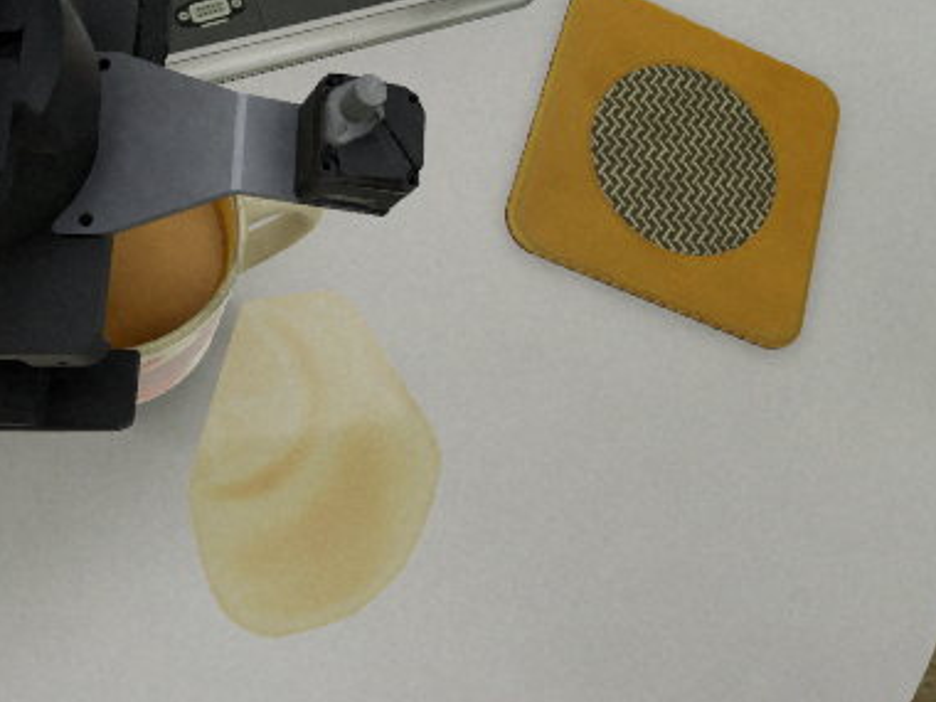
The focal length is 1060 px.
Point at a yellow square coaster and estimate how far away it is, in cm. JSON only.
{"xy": [634, 168], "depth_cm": 50.2}
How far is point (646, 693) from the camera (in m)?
0.430
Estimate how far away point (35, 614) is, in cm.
37.8
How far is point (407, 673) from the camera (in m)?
0.407
